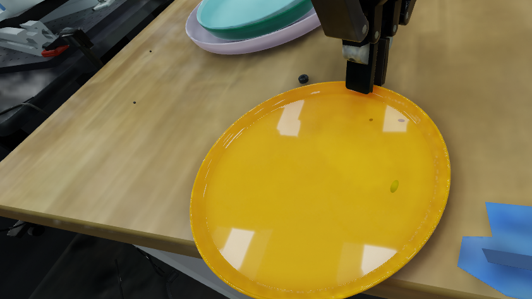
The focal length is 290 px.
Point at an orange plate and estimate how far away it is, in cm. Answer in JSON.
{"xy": [308, 221], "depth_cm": 18.0}
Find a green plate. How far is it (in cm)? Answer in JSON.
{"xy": [263, 29], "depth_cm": 34.9}
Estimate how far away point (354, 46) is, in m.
0.200
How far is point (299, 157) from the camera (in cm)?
21.5
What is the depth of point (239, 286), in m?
0.158
